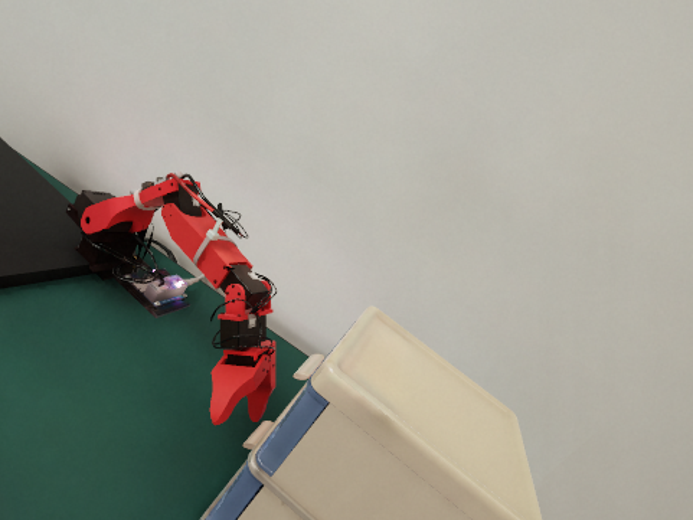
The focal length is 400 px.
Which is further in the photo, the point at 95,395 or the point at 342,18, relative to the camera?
the point at 342,18

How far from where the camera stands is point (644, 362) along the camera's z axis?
18.54 inches

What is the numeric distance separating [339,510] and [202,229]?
235 millimetres

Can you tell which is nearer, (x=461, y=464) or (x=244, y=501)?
(x=461, y=464)

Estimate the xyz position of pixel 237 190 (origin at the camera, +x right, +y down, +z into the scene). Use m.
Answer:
(-0.142, -0.089, 0.504)

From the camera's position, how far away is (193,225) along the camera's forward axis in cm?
33.2

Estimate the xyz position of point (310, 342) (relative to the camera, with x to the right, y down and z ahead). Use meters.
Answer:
(-0.050, 0.112, 0.539)

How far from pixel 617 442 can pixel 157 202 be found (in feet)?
1.975

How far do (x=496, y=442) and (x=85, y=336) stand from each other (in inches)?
13.77

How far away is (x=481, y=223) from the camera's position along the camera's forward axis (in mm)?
464

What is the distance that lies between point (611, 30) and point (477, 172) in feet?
0.584

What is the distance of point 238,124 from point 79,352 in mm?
304

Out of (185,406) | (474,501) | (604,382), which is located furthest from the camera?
(604,382)

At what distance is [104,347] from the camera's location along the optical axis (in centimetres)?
35.1

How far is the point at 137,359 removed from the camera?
0.362m

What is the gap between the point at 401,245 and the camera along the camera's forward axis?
1.594 ft

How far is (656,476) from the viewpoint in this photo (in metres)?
0.502

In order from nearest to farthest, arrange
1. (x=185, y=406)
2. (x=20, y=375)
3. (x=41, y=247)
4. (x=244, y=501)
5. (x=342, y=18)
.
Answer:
(x=244, y=501), (x=20, y=375), (x=185, y=406), (x=41, y=247), (x=342, y=18)

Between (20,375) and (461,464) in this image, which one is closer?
(461,464)

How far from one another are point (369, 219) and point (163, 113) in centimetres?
29.4

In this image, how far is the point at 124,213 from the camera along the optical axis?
0.375 m

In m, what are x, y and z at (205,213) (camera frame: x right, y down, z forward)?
(-0.132, -0.043, 0.364)

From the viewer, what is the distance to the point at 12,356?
29.5cm
